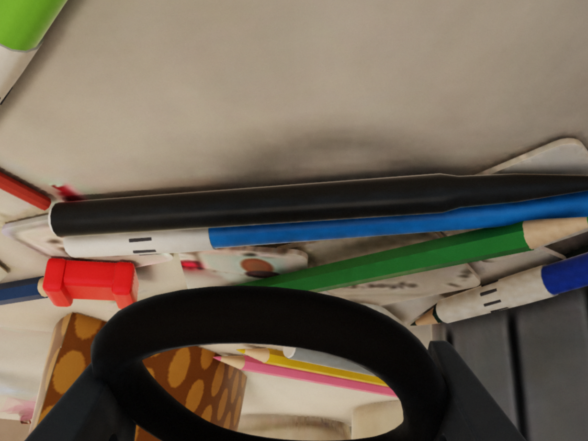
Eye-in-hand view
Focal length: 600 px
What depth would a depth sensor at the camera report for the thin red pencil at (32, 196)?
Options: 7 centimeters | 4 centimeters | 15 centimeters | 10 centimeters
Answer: 15 centimeters
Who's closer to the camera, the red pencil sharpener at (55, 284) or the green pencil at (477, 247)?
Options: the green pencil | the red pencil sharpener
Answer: the green pencil
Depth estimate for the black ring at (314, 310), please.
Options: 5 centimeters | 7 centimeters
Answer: 7 centimeters
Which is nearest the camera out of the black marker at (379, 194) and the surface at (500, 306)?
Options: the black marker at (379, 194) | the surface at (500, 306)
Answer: the black marker at (379, 194)
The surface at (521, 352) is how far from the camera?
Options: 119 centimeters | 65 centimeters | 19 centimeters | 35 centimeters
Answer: 19 centimeters
